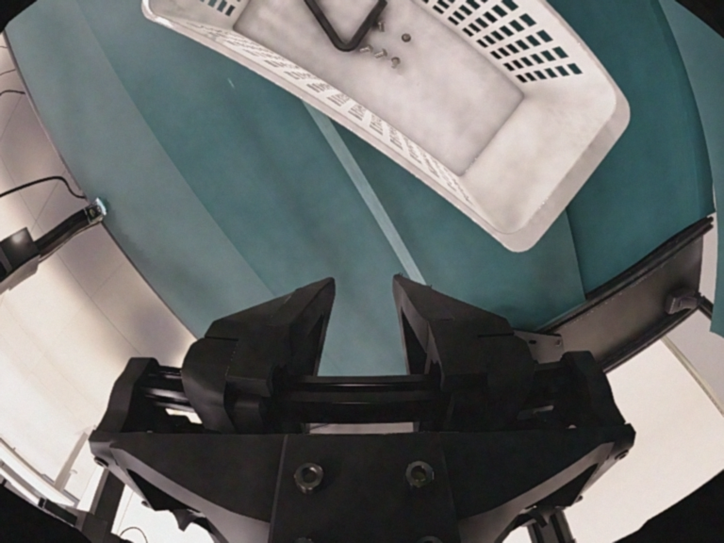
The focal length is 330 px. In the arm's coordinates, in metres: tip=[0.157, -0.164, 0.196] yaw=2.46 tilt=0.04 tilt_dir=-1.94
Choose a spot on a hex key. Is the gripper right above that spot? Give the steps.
Hex key: at (353, 45)
Spot straight below the gripper: (362, 195)
Offset right in the image ≈ -0.006 m
Offset up in the image ≈ 0.141 m
Image right, in the arm's axes = (cos(yaw), sin(yaw)) = (cos(2.46), sin(2.46)) = (-0.777, 0.630)
Image up, in the arm's axes = (-sin(yaw), cos(yaw)) = (-0.630, -0.777)
Move = offset right * image right + offset up * image up = -0.006 * (-0.777, 0.630) + 0.141 * (-0.630, -0.777) = (-0.084, -0.113) m
Goal = tip + move = (0.157, -0.164) + (-0.084, -0.113) = (0.073, -0.277) m
Distance to move = sqrt((-0.084)^2 + (-0.113)^2) = 0.141 m
Lined up (within 0.02 m)? 0.141 >= 0.02, so no
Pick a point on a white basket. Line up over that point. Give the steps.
White basket: at (517, 160)
Spot straight below the gripper: (362, 195)
Offset right in the image ≈ 0.121 m
Offset up in the image ≈ 0.051 m
Image right, in the arm's axes = (cos(yaw), sin(yaw)) = (cos(2.46), sin(2.46)) = (-0.777, 0.630)
Image up, in the arm's axes = (-sin(yaw), cos(yaw)) = (-0.630, -0.777)
Move = offset right * image right + offset up * image up = 0.121 * (-0.777, 0.630) + 0.051 * (-0.630, -0.777) = (-0.126, 0.037) m
Goal = tip + move = (0.157, -0.164) + (-0.126, 0.037) = (0.031, -0.127) m
Distance to move = sqrt((-0.126)^2 + 0.037^2) = 0.131 m
Lined up to begin with (within 0.02 m)? 0.131 >= 0.02, so no
